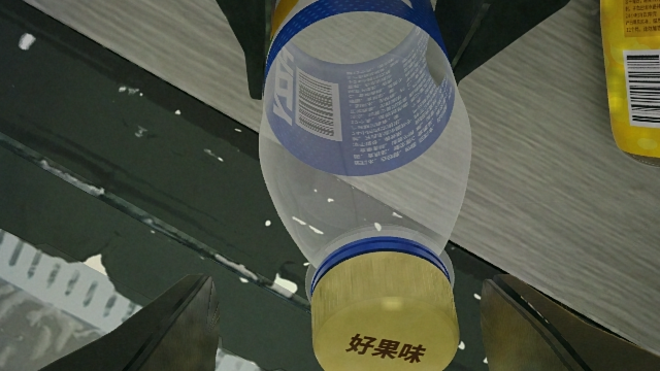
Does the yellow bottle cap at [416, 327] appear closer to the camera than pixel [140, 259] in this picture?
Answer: Yes.
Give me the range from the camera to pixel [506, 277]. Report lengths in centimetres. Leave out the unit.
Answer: 14.1
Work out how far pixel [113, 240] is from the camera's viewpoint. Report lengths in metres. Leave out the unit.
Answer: 0.384
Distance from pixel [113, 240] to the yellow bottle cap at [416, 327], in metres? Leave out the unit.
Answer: 0.273
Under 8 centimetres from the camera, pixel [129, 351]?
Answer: No.
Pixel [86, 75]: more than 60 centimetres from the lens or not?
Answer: No.
